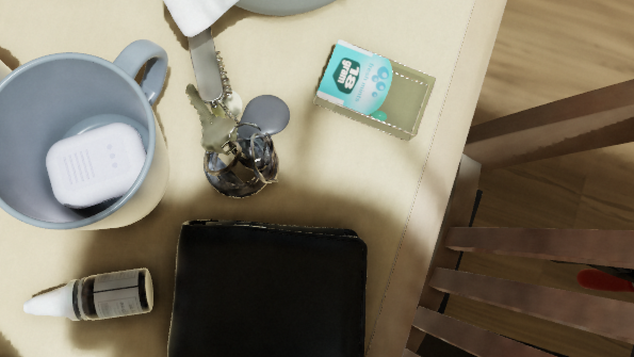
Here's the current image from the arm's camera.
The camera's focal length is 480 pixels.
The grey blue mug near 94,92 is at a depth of 259 millimeters.
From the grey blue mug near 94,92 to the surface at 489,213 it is 1041 millimeters.
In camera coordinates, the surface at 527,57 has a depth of 1238 millimeters.
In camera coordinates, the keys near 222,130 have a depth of 304 millimeters.
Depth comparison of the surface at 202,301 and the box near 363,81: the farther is the box near 363,81.
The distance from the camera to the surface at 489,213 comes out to 1161 millimeters.
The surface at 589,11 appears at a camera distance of 1282 millimeters.
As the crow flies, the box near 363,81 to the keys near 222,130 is 97 millimeters.
